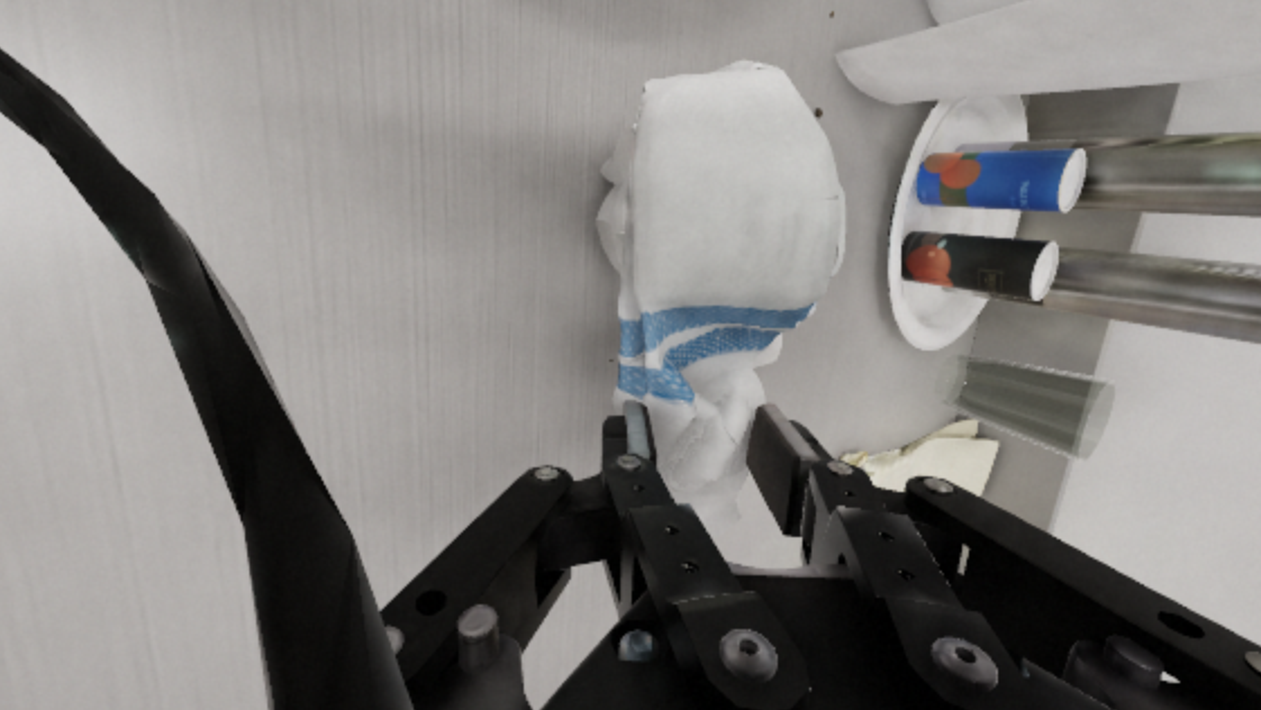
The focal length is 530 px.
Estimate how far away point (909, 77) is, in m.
0.322
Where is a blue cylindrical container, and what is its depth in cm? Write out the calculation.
Location: (1008, 169)
Opposite edges: (1001, 150), (1001, 208)
Apparent size = 208 - 150 = 58 px
Real size ~ 4.0 cm
Distance from the camera = focal length * real size / apparent size = 530 * 4.0 / 58 = 36.6 cm
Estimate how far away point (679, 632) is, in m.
0.070
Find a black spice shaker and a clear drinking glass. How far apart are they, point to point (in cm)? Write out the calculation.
Black spice shaker: at (976, 268), depth ~ 37.8 cm
Clear drinking glass: at (1057, 407), depth ~ 43.8 cm
Difference in the image plane ~ 15.6 cm
Depth difference = 43.8 - 37.8 = 6.0 cm
Straight-line distance = sqrt(difference in the image plane**2 + depth difference**2) = sqrt(15.6**2 + 6.0**2) = 16.7 cm
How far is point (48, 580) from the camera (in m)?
0.175
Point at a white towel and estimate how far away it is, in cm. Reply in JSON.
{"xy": [760, 187], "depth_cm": 12.9}
